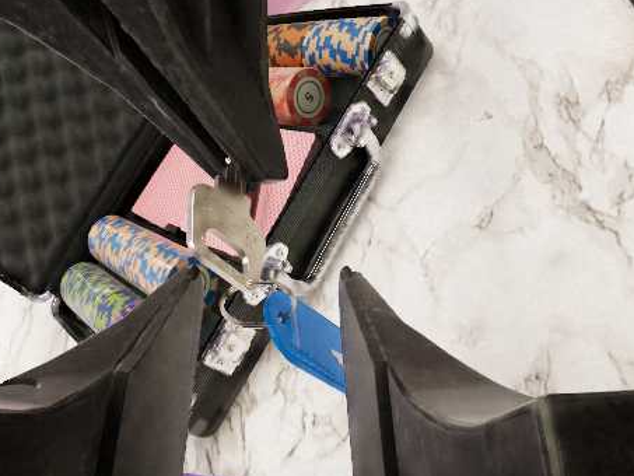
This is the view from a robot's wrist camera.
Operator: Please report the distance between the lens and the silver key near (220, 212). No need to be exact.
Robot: About 5in from the camera.
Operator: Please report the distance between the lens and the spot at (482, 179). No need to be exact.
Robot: About 12in from the camera.
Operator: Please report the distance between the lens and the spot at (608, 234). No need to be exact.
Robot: About 10in from the camera.
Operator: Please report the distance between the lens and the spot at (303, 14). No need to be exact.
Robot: About 17in from the camera.
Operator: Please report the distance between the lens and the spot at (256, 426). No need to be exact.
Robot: About 12in from the camera.
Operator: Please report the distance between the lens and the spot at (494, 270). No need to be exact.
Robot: About 11in from the camera.
